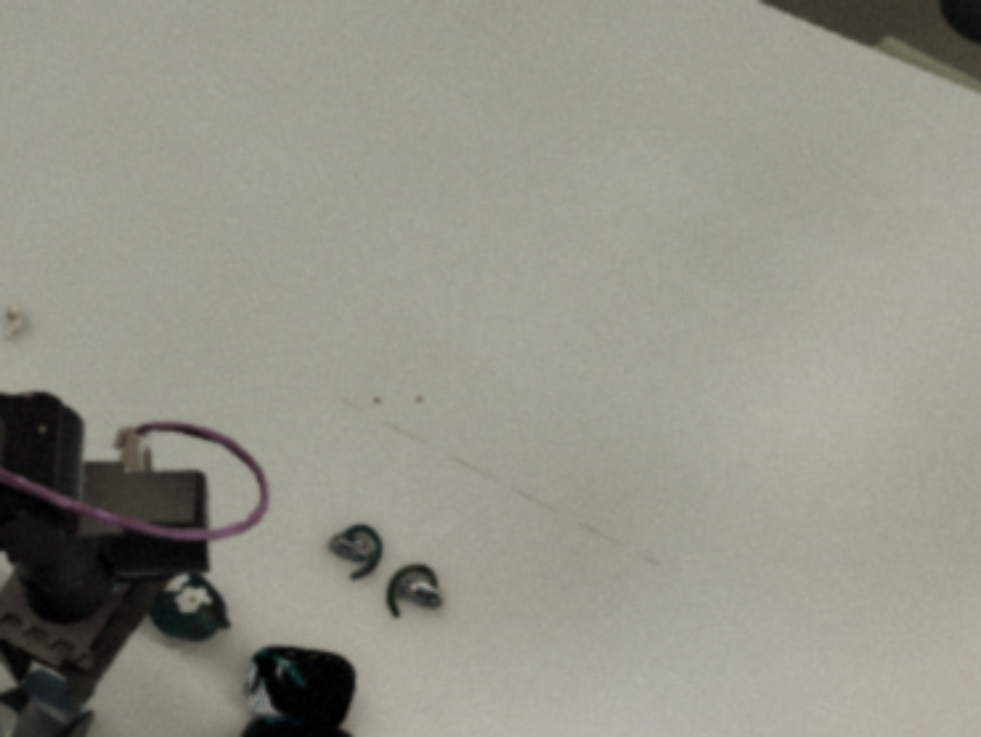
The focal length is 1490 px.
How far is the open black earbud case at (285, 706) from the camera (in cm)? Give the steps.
True size ≈ 7.4 cm
Opposite edges: (249, 705), (349, 709)
Apparent size = √((349 − 249)² + (709 − 705)²) = 100 px
Distance from the camera = focal length × true size / apparent size = 1490 × 7.4 / 100 = 110.3 cm
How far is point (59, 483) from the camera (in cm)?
83.8
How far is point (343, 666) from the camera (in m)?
1.08
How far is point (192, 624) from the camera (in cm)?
111.1
